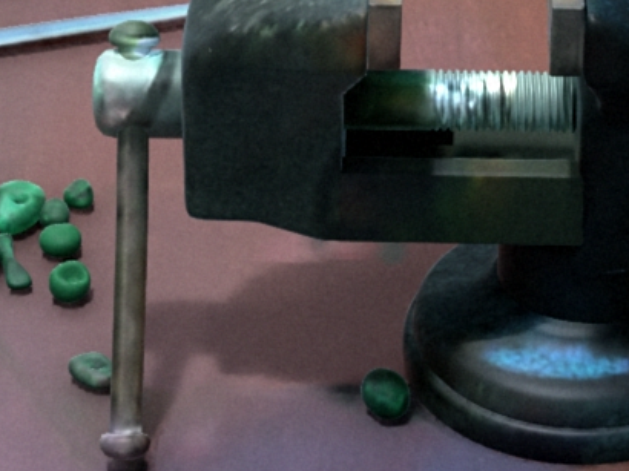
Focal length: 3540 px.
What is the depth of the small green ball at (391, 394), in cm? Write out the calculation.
Actual size ≈ 1.1 cm
Endpoints: (360, 394), (409, 394)
Size in pixels = 409 - 360 = 49 px
Depth = focal length × actual size / size in pixels = 3540 × 1.1 / 49 = 79.5 cm
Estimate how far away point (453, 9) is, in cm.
90.9
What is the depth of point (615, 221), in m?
0.739
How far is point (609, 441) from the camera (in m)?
0.747
